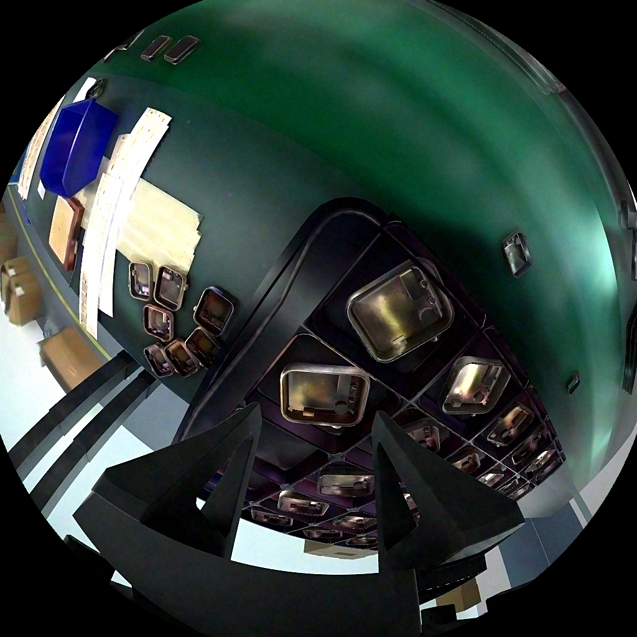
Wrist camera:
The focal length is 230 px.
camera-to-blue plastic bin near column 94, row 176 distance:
7 inches
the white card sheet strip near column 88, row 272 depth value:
8 inches
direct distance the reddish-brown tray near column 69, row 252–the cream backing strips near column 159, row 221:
8 inches
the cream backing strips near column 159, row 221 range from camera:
8 inches
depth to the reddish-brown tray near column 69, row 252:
8 inches
